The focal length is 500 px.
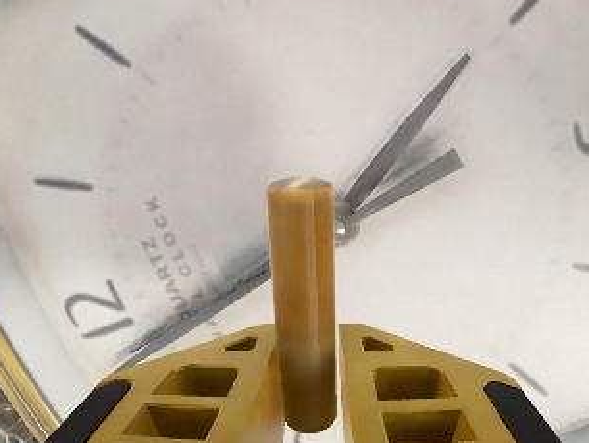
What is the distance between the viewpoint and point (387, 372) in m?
0.073

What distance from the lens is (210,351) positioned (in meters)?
0.082

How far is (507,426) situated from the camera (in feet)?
0.177

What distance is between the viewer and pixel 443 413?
6.0 centimetres

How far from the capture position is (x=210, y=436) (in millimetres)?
56

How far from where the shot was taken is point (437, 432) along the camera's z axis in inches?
2.46

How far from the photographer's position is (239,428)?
0.058 metres

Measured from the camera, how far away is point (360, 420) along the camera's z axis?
0.192ft

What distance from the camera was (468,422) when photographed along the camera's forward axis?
56 millimetres
